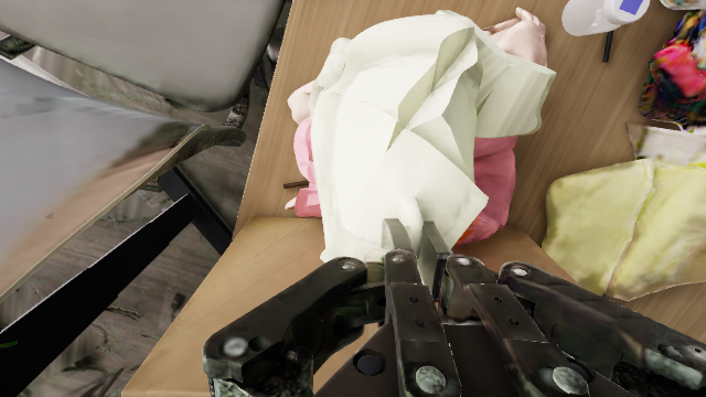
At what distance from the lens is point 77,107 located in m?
0.403

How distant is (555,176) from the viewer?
420 millimetres

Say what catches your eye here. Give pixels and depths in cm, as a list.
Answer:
- pale crumpled shirt (403, 85): 17.4 cm
- multicoloured packet (676, 72): 35.9 cm

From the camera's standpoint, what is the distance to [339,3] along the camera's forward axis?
360 millimetres

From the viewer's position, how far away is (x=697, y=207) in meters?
0.376

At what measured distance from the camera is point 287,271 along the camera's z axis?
0.320 m

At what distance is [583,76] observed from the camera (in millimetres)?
383

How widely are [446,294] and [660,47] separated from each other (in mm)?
421

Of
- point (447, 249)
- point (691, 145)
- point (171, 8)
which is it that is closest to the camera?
point (447, 249)

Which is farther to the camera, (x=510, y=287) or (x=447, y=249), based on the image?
(x=447, y=249)

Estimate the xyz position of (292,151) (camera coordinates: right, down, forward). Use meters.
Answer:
(-0.069, -0.054, 0.411)

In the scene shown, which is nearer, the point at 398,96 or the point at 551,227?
the point at 398,96

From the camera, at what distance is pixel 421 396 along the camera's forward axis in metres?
0.069

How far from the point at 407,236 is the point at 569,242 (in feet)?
1.181

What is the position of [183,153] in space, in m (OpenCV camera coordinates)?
(-0.190, -0.050, 0.402)

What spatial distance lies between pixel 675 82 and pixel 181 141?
1.662ft

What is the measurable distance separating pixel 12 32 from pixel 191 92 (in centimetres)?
25.6

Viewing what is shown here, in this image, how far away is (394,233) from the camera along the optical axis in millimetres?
150
